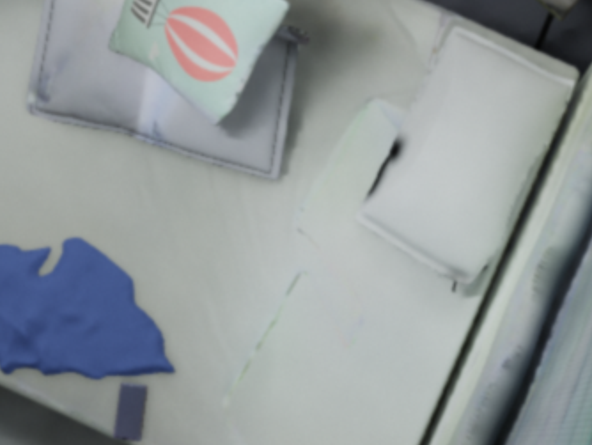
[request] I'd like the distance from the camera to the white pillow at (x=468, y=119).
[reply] around 368 centimetres
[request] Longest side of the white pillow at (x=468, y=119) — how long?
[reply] around 67 centimetres
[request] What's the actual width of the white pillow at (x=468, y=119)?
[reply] around 38 centimetres
